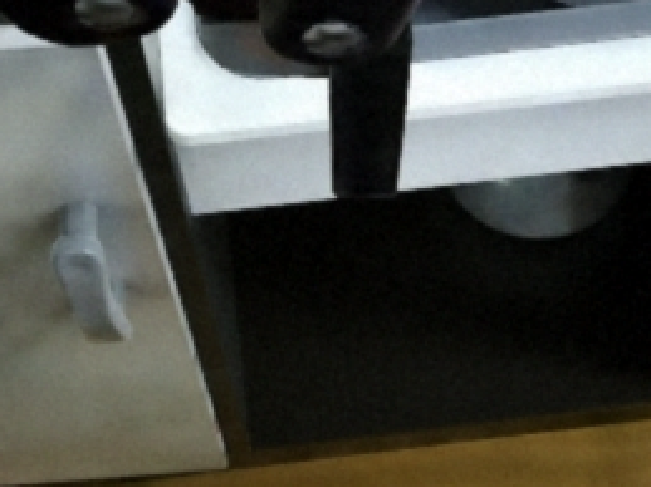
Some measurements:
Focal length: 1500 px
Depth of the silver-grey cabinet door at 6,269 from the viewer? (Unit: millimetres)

623mm

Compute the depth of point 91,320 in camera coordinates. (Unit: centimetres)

60.0cm

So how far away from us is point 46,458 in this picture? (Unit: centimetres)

88.0cm

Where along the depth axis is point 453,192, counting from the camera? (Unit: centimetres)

96.5cm

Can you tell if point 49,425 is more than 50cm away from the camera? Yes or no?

yes

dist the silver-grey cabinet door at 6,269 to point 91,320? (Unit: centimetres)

5.0cm

